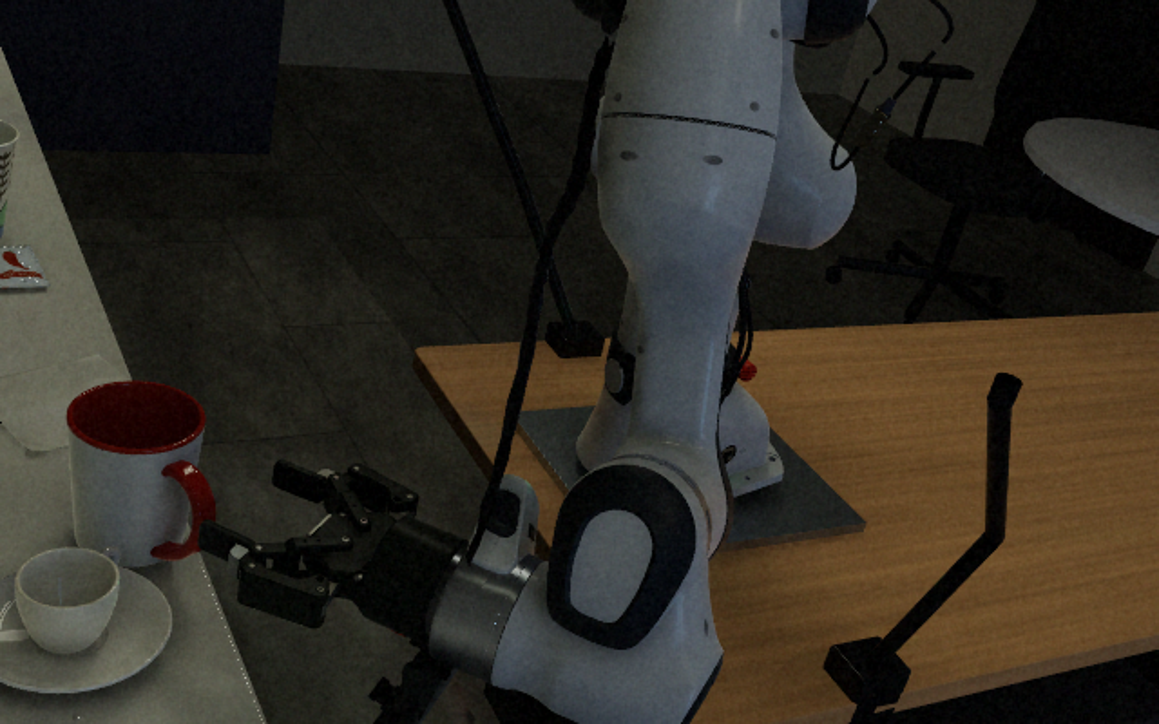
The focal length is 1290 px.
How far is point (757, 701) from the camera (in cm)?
109.8
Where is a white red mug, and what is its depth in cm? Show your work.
Location: (149, 502)
Opposite edges: (134, 380), (148, 564)
Apparent size = √((148 − 134)² + (564 − 380)²) = 185 px
Actual size ≈ 13.5 cm
Distance from the camera = focal length × actual size / apparent size = 1290 × 13.5 / 185 = 94.1 cm
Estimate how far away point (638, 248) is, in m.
0.80
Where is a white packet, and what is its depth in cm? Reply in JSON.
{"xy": [24, 274], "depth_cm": 125.2}
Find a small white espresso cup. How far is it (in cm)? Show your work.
Location: (60, 600)
Opposite edges: (67, 546), (67, 653)
Apparent size = 653 − 546 = 107 px
Actual size ≈ 7.0 cm
Distance from the camera = focal length × actual size / apparent size = 1290 × 7.0 / 107 = 84.4 cm
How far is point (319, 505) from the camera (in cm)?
254.5
